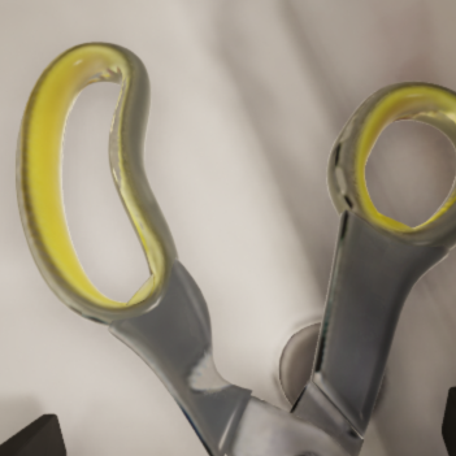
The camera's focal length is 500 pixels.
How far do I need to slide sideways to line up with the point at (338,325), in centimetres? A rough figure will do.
Looks like 2 centimetres to the right.

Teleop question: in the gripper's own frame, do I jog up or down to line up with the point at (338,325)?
In the gripper's frame, the vertical direction toward the point at (338,325) is up.

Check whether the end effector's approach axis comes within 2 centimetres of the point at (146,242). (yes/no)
no

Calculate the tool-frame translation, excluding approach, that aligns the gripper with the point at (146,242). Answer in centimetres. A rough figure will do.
The alignment correction needed for the point at (146,242) in the tool frame is 3 centimetres to the left and 3 centimetres up.

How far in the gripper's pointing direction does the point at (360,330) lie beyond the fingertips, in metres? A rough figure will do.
Still 0.01 metres.

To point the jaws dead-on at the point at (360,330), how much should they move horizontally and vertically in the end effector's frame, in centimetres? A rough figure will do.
Shift 3 centimetres to the right and 2 centimetres up.

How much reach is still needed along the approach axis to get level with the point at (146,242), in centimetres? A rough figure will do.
3 centimetres forward.

